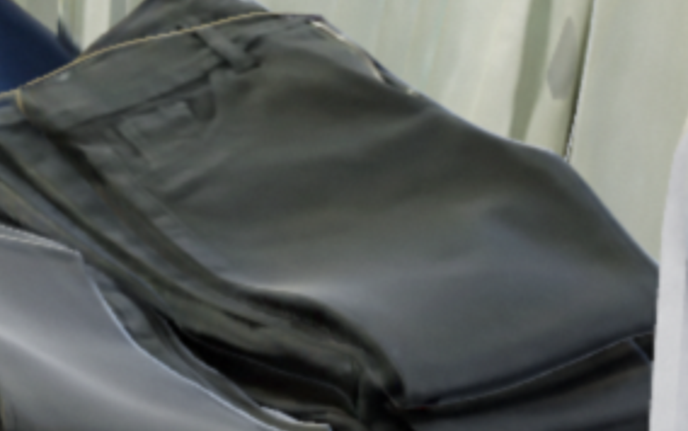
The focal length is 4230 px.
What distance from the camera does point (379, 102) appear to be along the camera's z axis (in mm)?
2408

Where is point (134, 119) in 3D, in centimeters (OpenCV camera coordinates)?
(-12.0, -5.5, 242.5)

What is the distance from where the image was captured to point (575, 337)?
2.214 m

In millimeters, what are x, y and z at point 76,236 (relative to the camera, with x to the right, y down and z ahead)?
(-149, 11, 2361)

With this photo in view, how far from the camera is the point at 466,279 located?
7.398 feet

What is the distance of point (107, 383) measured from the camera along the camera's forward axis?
2.138 metres

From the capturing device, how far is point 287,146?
2401 millimetres

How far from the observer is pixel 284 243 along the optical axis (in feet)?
7.656

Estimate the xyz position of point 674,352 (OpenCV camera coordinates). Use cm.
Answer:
(8.7, 3.6, 111.6)

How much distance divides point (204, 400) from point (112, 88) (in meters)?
0.333

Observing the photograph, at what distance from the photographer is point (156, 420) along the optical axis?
209.0 centimetres

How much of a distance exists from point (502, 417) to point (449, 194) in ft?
0.617

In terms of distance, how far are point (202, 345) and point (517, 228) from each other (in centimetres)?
18.3

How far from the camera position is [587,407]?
7.314 feet

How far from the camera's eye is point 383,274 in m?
2.265
